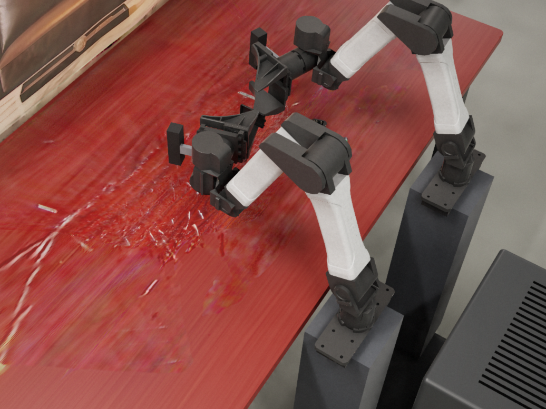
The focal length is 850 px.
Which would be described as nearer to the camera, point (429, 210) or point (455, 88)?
point (455, 88)

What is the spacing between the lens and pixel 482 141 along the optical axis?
9.953ft

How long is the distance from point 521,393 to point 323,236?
0.53 meters

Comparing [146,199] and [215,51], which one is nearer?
[146,199]

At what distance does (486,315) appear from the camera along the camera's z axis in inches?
69.47

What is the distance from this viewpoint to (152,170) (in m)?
1.86

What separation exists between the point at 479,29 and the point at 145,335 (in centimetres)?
124.1

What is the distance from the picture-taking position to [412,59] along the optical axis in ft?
7.07

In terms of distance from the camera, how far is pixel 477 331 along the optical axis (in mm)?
1737

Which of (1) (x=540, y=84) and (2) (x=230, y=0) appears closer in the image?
(2) (x=230, y=0)

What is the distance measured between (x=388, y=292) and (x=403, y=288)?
468 millimetres

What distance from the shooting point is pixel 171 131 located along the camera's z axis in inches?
64.01

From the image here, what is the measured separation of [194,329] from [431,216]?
61.1cm

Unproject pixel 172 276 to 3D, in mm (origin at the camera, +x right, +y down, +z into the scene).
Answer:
(-198, 142, 1678)

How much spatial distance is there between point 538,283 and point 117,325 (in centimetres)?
88.9

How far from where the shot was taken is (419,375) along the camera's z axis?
2.25 metres

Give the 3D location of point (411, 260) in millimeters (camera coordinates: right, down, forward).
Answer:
(327, 132, 2024)

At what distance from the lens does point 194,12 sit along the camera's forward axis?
2235 mm

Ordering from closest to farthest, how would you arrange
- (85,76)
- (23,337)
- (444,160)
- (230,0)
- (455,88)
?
(23,337) < (455,88) < (444,160) < (85,76) < (230,0)

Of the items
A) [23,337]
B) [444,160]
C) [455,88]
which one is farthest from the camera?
[444,160]

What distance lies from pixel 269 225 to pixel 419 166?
128.2cm

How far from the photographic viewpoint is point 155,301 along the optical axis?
163.8cm

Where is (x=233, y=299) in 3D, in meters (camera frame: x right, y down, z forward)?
(-0.077, 0.183, 1.651)
